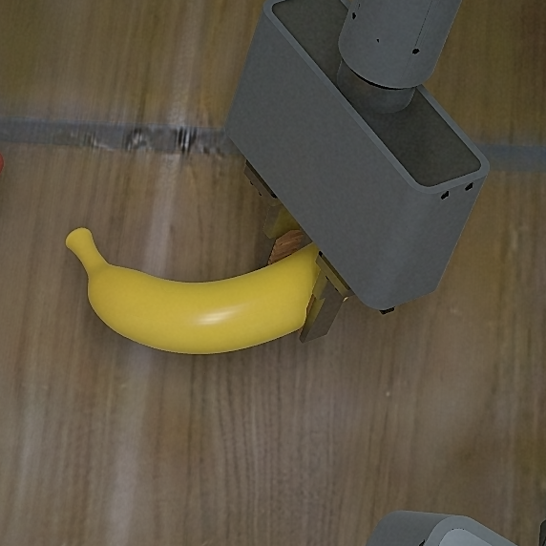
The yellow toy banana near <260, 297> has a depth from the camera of 4 feet.
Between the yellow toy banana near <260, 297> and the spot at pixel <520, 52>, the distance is 1 foot.
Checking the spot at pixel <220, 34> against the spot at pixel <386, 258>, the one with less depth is the spot at pixel <386, 258>.
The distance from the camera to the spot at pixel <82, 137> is 5 feet.
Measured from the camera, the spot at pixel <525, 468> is 4 feet away.
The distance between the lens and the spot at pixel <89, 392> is 4 feet.
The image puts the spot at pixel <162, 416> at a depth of 4 feet.
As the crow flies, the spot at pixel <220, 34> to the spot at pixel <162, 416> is 1 foot.
